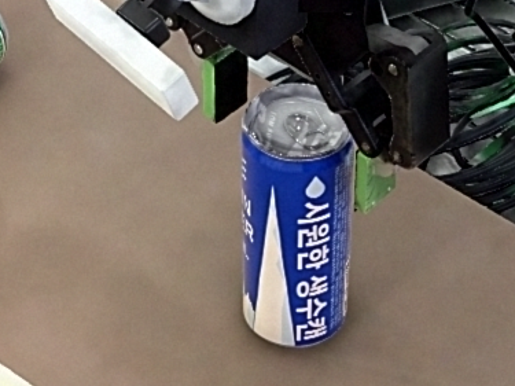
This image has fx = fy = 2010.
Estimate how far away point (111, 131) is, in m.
1.107
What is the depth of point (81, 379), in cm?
98.3
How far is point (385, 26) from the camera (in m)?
0.860
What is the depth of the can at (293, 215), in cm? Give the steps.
Physical size ≈ 5.2 cm
Endpoints: (241, 215), (351, 215)
Apparent size = 351 - 241 = 110 px
Depth = focal length · physical size / apparent size = 2010 · 5.2 / 110 = 95.0 cm
